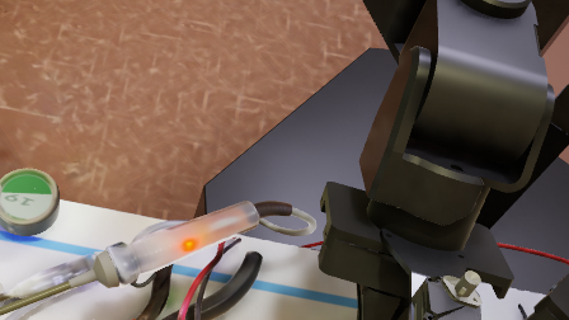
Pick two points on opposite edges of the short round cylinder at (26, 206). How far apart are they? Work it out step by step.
Actual size ≈ 5.2 cm
Edge pixels: (26, 169), (26, 235)
Apparent size = 235 - 169 = 66 px
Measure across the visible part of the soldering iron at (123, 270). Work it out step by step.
Actual size ≈ 2.8 cm
Edge pixels: (114, 244), (128, 285)
Apparent size = √((128 - 114)² + (285 - 244)²) = 43 px
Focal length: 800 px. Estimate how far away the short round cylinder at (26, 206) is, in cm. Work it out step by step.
Distance from the camera = focal length · actual size / apparent size = 800 · 5.2 / 66 = 63.0 cm
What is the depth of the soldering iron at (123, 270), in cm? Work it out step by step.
Distance from the camera = focal length · actual size / apparent size = 800 · 2.8 / 43 = 52.1 cm
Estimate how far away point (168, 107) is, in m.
1.71
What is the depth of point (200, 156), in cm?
164.6
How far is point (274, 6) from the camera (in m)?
1.94
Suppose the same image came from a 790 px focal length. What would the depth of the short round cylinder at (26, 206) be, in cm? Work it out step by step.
Distance from the camera = focal length · actual size / apparent size = 790 · 5.2 / 66 = 62.2 cm
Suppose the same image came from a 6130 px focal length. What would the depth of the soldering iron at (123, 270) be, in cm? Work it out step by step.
Distance from the camera = focal length · actual size / apparent size = 6130 · 2.8 / 43 = 399.2 cm
